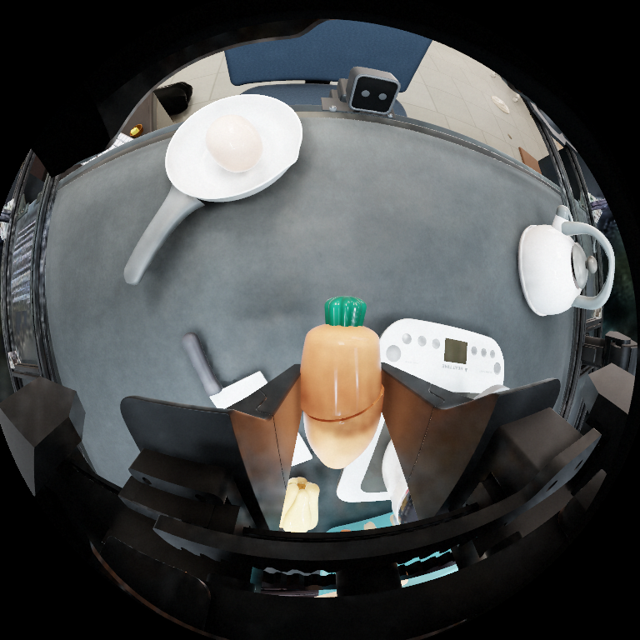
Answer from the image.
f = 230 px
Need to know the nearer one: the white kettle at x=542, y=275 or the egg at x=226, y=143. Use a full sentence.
Between the white kettle at x=542, y=275 and the egg at x=226, y=143, the one that comes first in depth is the egg.

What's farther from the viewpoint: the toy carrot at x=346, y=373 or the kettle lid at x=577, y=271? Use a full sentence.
When the toy carrot at x=346, y=373 and the kettle lid at x=577, y=271 are compared by camera distance, the farther is the kettle lid.

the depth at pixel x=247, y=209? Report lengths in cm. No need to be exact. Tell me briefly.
The camera is separated from pixel x=247, y=209 by 17 cm.

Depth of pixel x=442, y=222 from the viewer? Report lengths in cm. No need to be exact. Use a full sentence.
From where the picture was taken, pixel x=442, y=222 is about 19 cm away.

